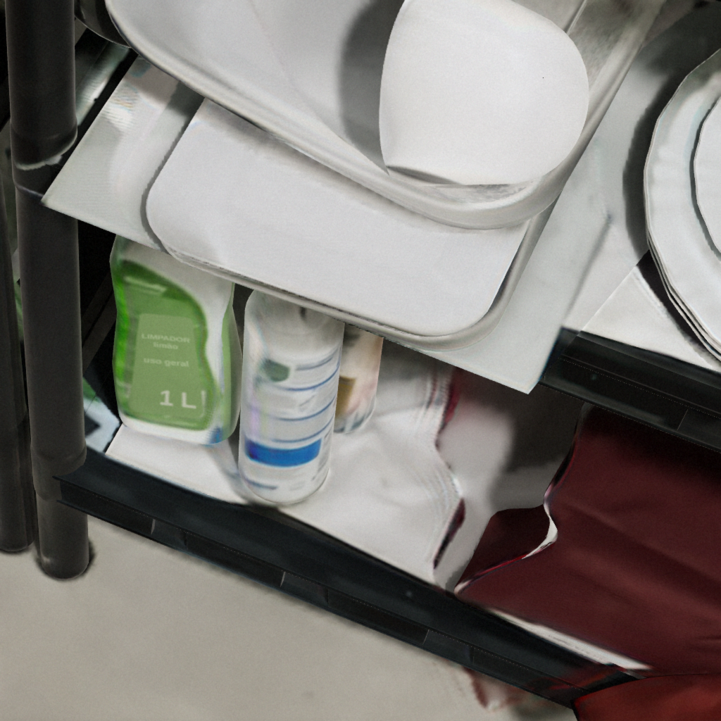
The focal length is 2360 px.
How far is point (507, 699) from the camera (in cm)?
164.6
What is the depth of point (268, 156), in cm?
127.1
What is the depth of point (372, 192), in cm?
125.9
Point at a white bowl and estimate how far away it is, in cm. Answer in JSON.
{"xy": [481, 58], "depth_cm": 115.0}
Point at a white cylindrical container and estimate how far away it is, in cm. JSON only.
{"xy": [289, 429], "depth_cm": 146.9}
